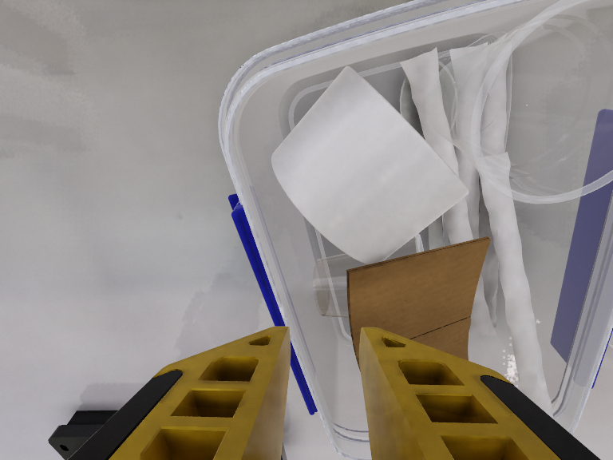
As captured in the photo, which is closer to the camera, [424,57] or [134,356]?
[424,57]

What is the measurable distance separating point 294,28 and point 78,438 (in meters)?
0.344

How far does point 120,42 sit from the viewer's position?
13.3 cm

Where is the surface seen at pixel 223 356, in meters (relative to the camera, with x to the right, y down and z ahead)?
(-0.020, 0.031, 0.073)

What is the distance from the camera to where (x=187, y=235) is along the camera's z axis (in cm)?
18.0

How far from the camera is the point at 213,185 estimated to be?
0.164 metres

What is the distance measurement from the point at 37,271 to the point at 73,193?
73 mm

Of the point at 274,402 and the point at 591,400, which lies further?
the point at 591,400

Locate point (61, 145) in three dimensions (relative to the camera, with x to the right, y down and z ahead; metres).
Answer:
(-0.127, -0.044, 0.157)

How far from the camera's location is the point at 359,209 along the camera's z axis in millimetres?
95

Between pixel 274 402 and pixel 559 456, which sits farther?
pixel 274 402

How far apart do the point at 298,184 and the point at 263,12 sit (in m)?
0.081

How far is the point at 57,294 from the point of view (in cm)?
20.8

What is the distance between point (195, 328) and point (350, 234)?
0.168 m

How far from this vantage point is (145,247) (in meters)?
0.186

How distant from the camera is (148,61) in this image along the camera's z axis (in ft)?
0.447

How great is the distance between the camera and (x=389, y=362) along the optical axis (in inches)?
2.75

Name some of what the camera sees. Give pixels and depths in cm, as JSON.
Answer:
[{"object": "white wrapped straw", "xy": [512, 244], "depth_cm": 13.3}, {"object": "white roll", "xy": [347, 199], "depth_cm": 9.4}]
